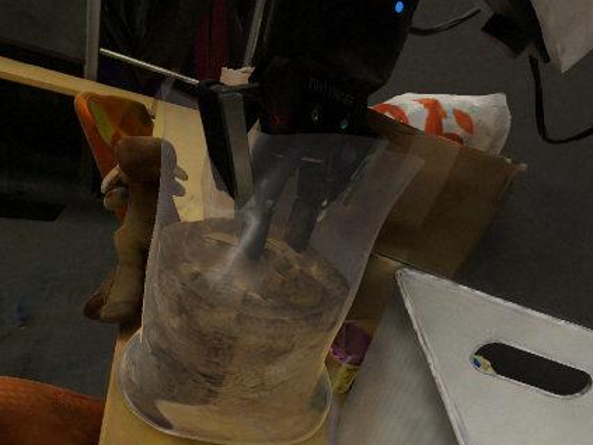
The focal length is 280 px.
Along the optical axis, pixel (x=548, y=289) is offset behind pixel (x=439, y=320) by 157 mm.
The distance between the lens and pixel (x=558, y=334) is 215 mm.
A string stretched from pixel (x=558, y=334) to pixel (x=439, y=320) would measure 90 mm.
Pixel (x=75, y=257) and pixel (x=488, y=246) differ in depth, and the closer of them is pixel (x=488, y=246).
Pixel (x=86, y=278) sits 1311 mm from the camera.
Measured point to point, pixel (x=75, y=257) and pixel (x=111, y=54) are 1136 mm apart.
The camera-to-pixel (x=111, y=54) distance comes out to 1597 mm.
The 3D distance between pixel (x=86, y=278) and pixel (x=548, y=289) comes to 1609 mm.
